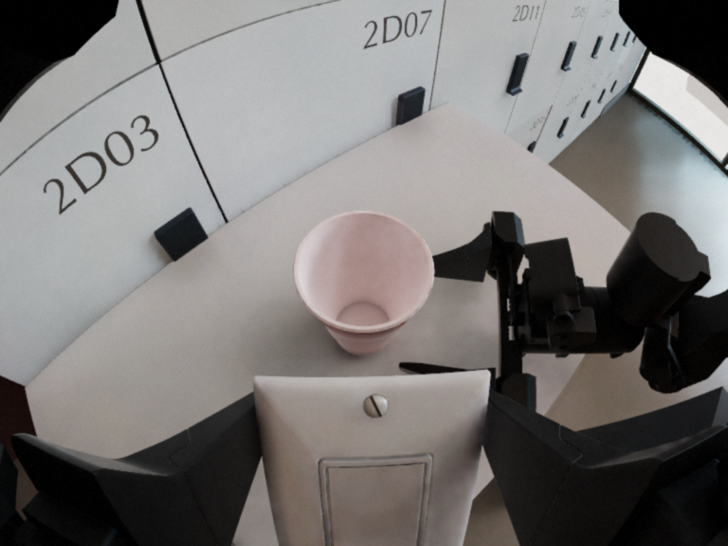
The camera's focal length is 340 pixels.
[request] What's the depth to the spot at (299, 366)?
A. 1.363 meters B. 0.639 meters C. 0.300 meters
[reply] C. 0.300 meters
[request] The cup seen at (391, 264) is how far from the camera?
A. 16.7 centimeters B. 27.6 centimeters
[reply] B. 27.6 centimeters
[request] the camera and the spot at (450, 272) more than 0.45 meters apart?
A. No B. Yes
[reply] A. No
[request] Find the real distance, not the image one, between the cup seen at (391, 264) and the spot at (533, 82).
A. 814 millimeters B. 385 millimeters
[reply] A. 814 millimeters
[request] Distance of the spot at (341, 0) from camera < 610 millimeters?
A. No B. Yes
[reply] B. Yes
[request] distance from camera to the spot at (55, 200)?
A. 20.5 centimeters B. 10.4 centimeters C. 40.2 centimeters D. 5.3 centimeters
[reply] A. 20.5 centimeters
